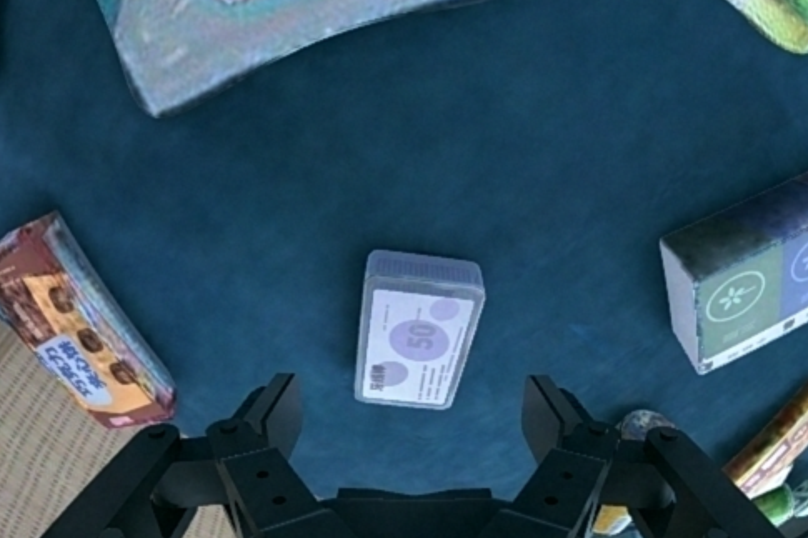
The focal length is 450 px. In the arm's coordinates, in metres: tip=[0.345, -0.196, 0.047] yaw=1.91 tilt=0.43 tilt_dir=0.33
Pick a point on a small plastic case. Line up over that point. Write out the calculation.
Small plastic case: pixel (433, 315)
Spot straight below the gripper: (412, 283)
Gap right in the image ≈ 0.010 m
Gap up in the image ≈ -0.019 m
Image right, in the arm's axes = (cos(yaw), sin(yaw)) = (cos(1.91), sin(1.91)) = (-0.333, 0.943)
Image up, in the arm's axes = (-sin(yaw), cos(yaw)) = (-0.943, -0.333)
Move = gap right × image right + gap up × image up = 0.010 × (-0.333, 0.943) + (-0.019) × (-0.943, -0.333) = (0.015, 0.016) m
Target = tip + move = (0.345, -0.196) + (0.015, 0.016) = (0.360, -0.180) m
Length of the move = √(0.015² + 0.016²) = 0.022 m
Lined up before the move (within 0.02 m)? 0.022 ≥ 0.02, so no
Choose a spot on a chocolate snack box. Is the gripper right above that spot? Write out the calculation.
Chocolate snack box: pixel (55, 267)
Spot straight below the gripper: (412, 283)
Gap right in the image ≈ -0.185 m
Gap up in the image ≈ 0.019 m
Image right, in the arm's axes = (cos(yaw), sin(yaw)) = (cos(1.91), sin(1.91)) = (-0.333, 0.943)
Image up, in the arm's axes = (-sin(yaw), cos(yaw)) = (-0.943, -0.333)
Move = gap right × image right + gap up × image up = -0.185 × (-0.333, 0.943) + 0.019 × (-0.943, -0.333) = (0.044, -0.181) m
Target = tip + move = (0.345, -0.196) + (0.044, -0.181) = (0.389, -0.377) m
Length of the move = √(0.044² + (-0.181)²) = 0.186 m
Lined up (within 0.02 m)? 0.186 ≥ 0.02, so no
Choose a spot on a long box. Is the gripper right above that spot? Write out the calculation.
Long box: pixel (752, 250)
Spot straight below the gripper: (412, 283)
Gap right in the image ≈ 0.163 m
Gap up in the image ≈ 0.034 m
Image right, in the arm's axes = (cos(yaw), sin(yaw)) = (cos(1.91), sin(1.91)) = (-0.333, 0.943)
Image up, in the arm's axes = (-sin(yaw), cos(yaw)) = (-0.943, -0.333)
Move = gap right × image right + gap up × image up = 0.163 × (-0.333, 0.943) + 0.034 × (-0.943, -0.333) = (-0.086, 0.142) m
Target = tip + move = (0.345, -0.196) + (-0.086, 0.142) = (0.259, -0.054) m
Length of the move = √((-0.086)² + 0.142²) = 0.166 m
Lined up (within 0.02 m)? 0.166 ≥ 0.02, so no
